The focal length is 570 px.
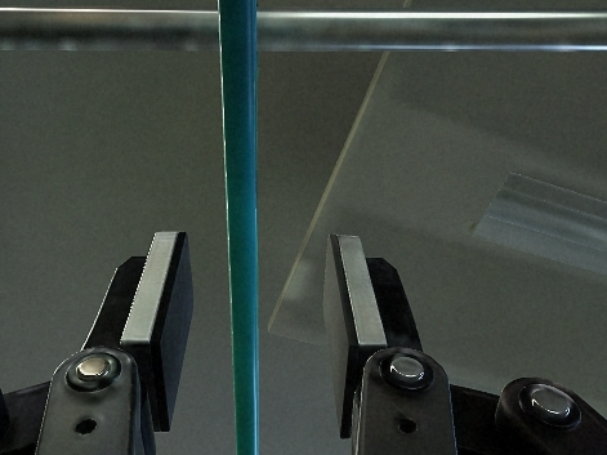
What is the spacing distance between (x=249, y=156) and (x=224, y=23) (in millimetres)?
37

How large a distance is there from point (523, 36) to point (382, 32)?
84mm

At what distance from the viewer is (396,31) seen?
341 mm

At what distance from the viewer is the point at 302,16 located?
33.6cm

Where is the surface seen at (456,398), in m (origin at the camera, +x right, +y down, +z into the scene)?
(0.023, 0.026, 0.087)

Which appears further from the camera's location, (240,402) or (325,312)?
(240,402)

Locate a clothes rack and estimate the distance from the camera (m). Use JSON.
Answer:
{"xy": [558, 26], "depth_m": 0.347}

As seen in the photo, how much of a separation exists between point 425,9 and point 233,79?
9.26 inches

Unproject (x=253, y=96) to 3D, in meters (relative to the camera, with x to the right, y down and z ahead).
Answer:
(-0.014, -0.035, 0.153)

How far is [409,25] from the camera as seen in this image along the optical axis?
0.341 meters

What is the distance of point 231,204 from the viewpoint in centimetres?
16.8

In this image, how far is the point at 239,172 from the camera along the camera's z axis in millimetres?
162

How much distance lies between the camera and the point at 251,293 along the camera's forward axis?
186mm

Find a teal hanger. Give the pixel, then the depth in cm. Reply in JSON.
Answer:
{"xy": [244, 58], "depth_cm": 14.5}

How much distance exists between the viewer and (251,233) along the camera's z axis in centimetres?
17.4

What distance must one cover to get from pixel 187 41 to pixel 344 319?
0.923 ft

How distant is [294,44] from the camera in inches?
13.48

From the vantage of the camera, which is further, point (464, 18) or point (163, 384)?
point (464, 18)

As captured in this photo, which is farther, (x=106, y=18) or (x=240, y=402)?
(x=106, y=18)
